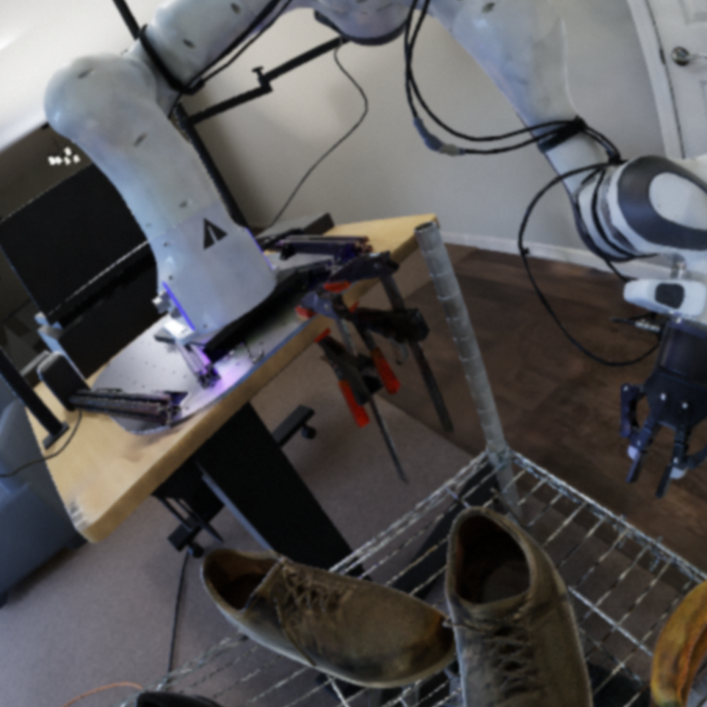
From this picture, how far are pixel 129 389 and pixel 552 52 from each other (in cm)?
68.4

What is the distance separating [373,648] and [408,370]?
59.79 inches

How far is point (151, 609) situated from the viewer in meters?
1.270

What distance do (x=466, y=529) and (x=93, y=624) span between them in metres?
1.603

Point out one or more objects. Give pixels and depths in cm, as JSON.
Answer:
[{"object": "metal wire shelf rack", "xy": [483, 406], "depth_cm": 50.9}]

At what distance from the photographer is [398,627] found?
0.348 meters

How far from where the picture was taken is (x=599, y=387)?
4.355ft

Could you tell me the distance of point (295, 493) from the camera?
640mm

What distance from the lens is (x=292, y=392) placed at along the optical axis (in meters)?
2.044

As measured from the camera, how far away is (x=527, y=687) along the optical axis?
252 mm

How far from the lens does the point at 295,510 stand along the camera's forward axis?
2.110 ft

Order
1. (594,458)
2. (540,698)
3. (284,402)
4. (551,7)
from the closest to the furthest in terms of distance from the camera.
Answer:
1. (540,698)
2. (551,7)
3. (594,458)
4. (284,402)

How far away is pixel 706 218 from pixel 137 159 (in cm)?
59.0

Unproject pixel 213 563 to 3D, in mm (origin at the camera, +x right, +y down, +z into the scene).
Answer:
(-158, 235, 464)

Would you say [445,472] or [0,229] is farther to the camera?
[445,472]

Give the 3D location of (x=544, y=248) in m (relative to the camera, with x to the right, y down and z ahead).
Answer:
(0.941, -0.530, 2.107)

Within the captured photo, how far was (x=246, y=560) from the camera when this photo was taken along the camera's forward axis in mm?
474

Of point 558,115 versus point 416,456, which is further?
point 416,456
